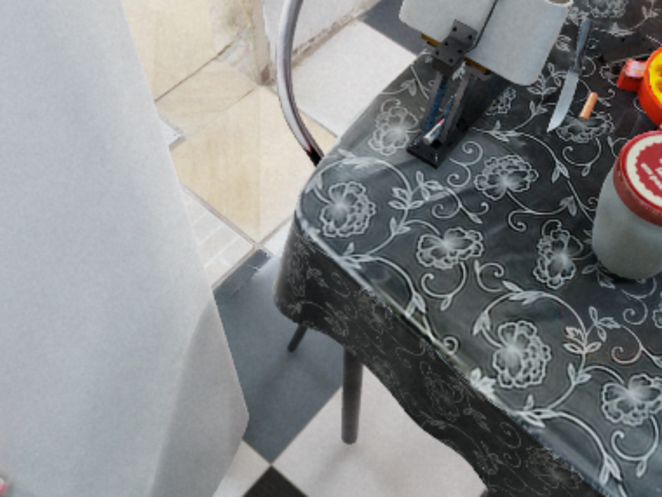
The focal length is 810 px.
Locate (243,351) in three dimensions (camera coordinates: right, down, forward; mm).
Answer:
(-169, 200, 1594)

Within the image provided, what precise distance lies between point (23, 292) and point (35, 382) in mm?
112

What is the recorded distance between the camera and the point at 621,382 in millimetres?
746

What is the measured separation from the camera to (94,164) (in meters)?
0.668

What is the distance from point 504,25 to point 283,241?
3.338 feet

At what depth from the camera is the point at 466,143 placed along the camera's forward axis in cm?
90.0

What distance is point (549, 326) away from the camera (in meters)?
0.778

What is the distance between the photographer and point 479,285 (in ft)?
2.636

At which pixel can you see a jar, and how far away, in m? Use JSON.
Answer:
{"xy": [622, 229], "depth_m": 0.727}

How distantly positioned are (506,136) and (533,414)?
1.085 feet

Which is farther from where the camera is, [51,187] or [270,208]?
[270,208]

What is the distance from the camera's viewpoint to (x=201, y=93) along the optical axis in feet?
6.345

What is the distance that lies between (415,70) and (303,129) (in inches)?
6.15

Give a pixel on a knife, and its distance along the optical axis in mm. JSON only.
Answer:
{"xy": [574, 77], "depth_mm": 946}

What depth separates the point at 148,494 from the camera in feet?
3.603

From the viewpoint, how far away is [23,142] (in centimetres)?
57.7

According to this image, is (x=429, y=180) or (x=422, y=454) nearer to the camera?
(x=429, y=180)

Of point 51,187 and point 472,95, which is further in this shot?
point 472,95

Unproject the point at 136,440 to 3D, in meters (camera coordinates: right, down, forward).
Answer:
(-0.227, 0.226, 0.980)
